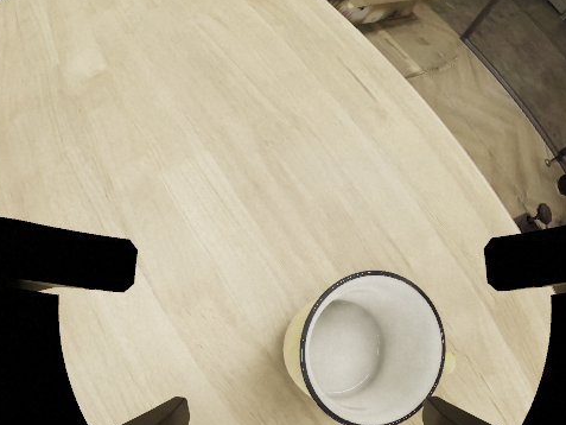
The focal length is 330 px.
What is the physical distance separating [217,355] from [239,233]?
0.101 m

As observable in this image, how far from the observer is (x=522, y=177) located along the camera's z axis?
135.6 cm

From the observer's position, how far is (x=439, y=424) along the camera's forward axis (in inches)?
3.31

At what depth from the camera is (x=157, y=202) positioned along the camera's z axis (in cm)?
27.1

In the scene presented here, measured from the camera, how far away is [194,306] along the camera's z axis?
24.7 cm

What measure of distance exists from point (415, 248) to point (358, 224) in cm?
6.3

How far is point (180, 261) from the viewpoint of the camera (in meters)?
0.258

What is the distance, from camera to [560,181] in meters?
1.378

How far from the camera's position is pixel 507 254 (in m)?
0.016

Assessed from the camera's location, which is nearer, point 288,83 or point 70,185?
point 70,185

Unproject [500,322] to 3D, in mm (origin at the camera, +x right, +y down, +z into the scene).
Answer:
(230, 117, 290)

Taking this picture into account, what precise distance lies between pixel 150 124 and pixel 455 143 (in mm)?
346

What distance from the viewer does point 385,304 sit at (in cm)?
22.7

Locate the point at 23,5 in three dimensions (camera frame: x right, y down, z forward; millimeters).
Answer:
(-404, -317, 333)

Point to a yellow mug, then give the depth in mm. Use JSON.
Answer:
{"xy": [350, 374], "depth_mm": 238}

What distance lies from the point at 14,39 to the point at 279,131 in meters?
0.395

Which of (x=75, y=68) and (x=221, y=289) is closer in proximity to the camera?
(x=221, y=289)

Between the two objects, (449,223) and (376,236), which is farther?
(449,223)
